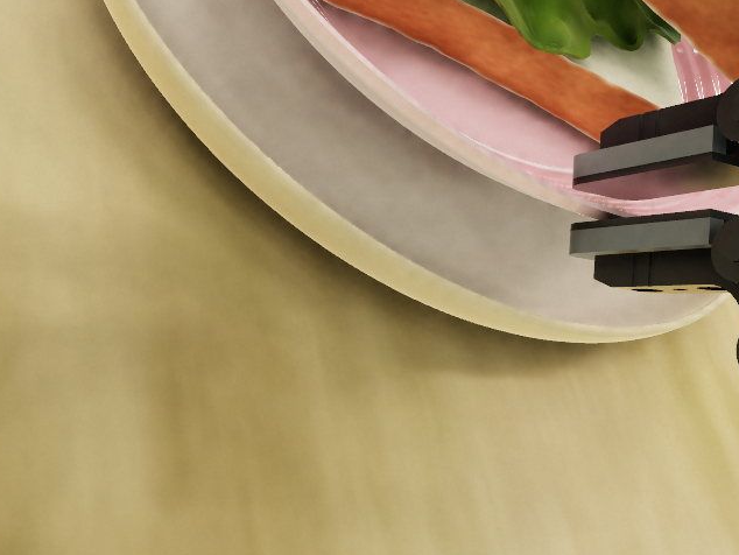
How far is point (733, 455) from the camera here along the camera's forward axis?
0.277m

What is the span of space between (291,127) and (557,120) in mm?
70

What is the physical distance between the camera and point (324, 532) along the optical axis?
0.633 ft

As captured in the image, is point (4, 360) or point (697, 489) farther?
point (697, 489)

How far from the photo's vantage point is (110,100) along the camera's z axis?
22.2 centimetres

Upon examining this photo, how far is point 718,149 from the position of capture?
19.5 cm

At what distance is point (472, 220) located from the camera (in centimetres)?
26.1

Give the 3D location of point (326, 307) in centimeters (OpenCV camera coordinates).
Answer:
(-0.9, 0.7, 22.5)

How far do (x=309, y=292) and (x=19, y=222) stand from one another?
6.4cm

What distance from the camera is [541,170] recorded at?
0.246 m

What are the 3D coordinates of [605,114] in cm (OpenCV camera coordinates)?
(5.8, -4.0, 25.7)

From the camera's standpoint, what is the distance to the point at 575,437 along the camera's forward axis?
0.246m

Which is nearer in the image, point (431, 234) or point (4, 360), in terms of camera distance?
point (4, 360)

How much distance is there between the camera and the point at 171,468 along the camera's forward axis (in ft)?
0.598

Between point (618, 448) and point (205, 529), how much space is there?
0.382ft

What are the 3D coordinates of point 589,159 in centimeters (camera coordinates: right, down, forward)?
(4.6, -2.5, 21.9)

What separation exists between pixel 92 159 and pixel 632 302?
148 millimetres

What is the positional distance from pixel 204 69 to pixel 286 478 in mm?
100

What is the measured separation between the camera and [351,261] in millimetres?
218

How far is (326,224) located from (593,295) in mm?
94
